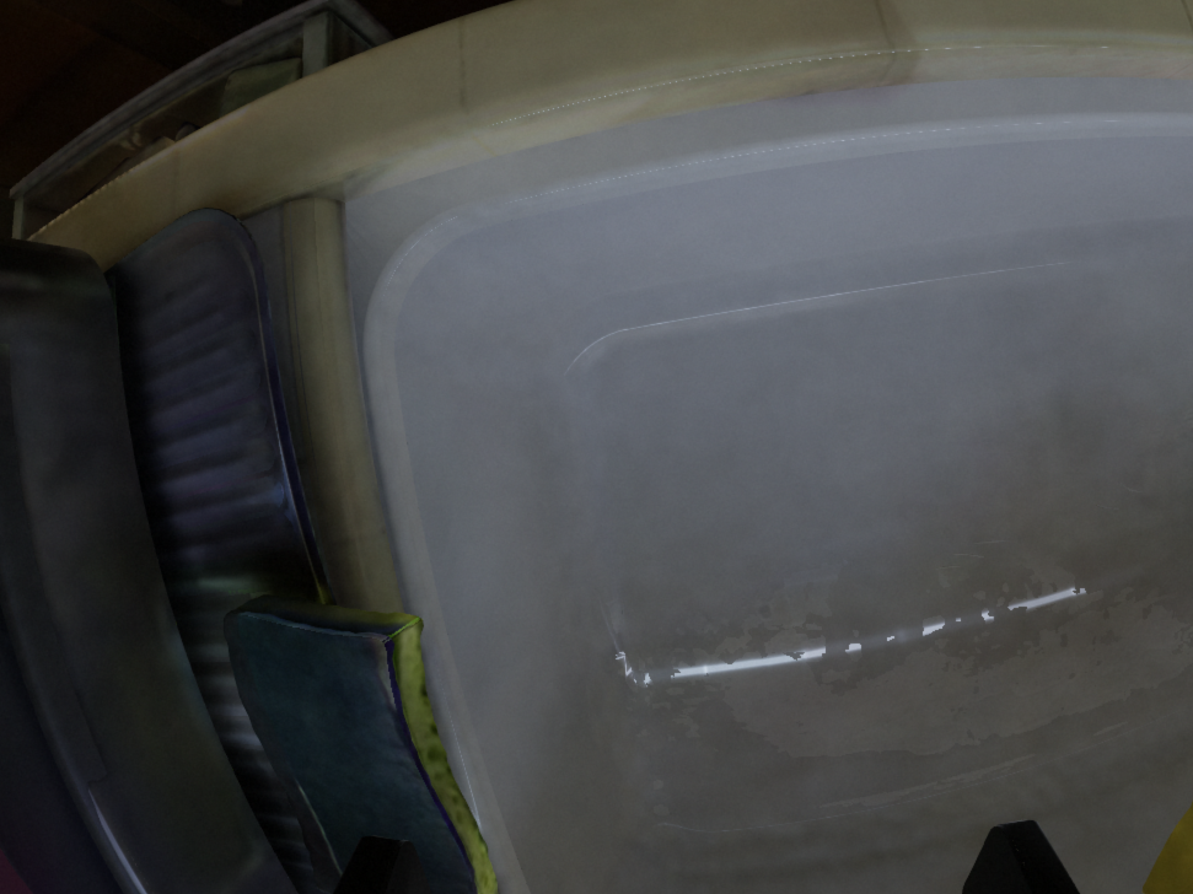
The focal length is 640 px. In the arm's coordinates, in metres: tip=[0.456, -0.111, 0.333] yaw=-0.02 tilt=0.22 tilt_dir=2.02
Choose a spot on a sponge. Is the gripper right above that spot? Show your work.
Sponge: at (348, 741)
Spot straight below the gripper: (727, 501)
Offset right in the image ≈ -0.107 m
Offset up in the image ≈ -0.034 m
Image right, in the arm's axes = (cos(yaw), sin(yaw)) = (cos(-0.02), sin(-0.02)) = (1.000, -0.020)
Image up, in the arm's axes = (-sin(yaw), cos(yaw)) = (0.020, 1.000)
Move = offset right × image right + offset up × image up = -0.107 × (1.000, -0.020) + (-0.034) × (0.020, 1.000) = (-0.108, -0.032) m
Goal = tip + move = (0.456, -0.111) + (-0.108, -0.032) = (0.348, -0.143) m
Distance to move = √((-0.108)² + (-0.032)²) = 0.113 m
Lined up (within 0.02 m)? 0.113 ≥ 0.02, so no
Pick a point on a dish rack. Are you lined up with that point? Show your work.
Dish rack: at (178, 801)
Spot straight below the gripper: (727, 501)
Offset right in the image ≈ -0.179 m
Offset up in the image ≈ -0.072 m
Image right, in the arm's axes = (cos(yaw), sin(yaw)) = (cos(-0.02), sin(-0.02)) = (1.000, -0.020)
Image up, in the arm's axes = (-sin(yaw), cos(yaw)) = (0.020, 1.000)
Move = offset right × image right + offset up × image up = -0.179 × (1.000, -0.020) + (-0.072) × (0.020, 1.000) = (-0.180, -0.068) m
Goal = tip + move = (0.456, -0.111) + (-0.180, -0.068) = (0.276, -0.179) m
Distance to move = √((-0.180)² + (-0.068)²) = 0.192 m
Lined up (within 0.02 m)? 0.192 ≥ 0.02, so no
